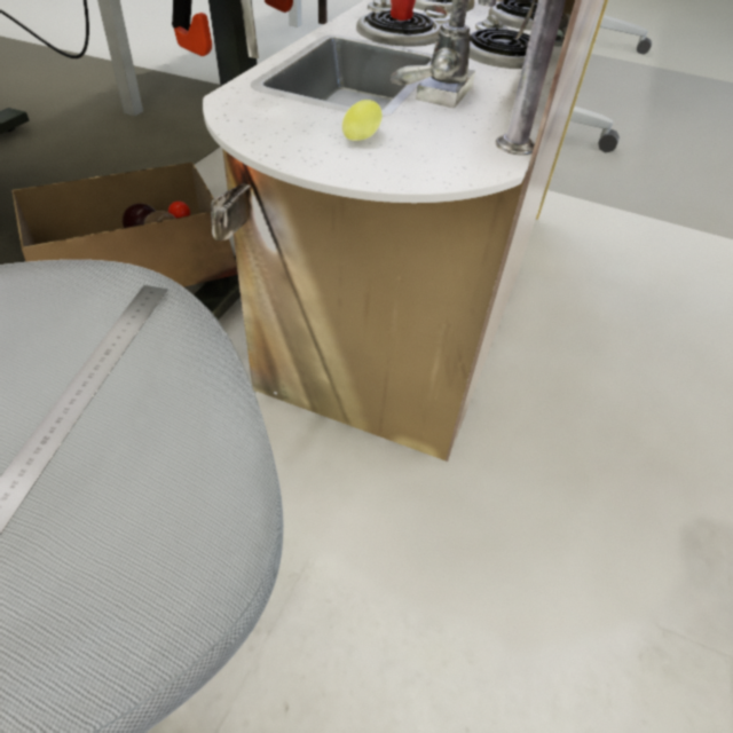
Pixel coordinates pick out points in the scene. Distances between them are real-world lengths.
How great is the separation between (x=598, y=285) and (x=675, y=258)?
28.3 centimetres

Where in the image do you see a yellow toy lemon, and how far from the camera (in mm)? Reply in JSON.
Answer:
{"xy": [360, 113], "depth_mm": 602}

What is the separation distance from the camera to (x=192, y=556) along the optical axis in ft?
1.26

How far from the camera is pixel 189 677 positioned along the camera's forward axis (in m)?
0.34

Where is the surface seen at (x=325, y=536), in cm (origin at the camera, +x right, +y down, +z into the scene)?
(-6.4, 26.7, 90.6)

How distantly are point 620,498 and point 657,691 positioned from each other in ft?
0.99

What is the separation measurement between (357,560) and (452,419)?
268 millimetres

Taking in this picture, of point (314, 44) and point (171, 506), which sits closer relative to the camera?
point (171, 506)

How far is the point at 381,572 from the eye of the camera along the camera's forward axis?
34.32 inches

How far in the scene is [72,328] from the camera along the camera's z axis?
1.727ft

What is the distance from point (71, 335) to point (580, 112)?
1.85 m

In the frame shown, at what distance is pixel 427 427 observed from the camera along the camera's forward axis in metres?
0.98

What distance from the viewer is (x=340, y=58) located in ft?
2.86

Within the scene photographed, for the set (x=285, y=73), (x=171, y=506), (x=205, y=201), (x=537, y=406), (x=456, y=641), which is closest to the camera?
(x=171, y=506)

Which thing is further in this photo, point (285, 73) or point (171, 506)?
point (285, 73)

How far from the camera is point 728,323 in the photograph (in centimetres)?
134.6

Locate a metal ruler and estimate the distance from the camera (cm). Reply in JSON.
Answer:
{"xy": [23, 475], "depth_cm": 41.2}

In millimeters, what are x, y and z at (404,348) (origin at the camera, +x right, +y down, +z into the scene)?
(58, -27, 878)

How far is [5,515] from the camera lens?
1.277 feet
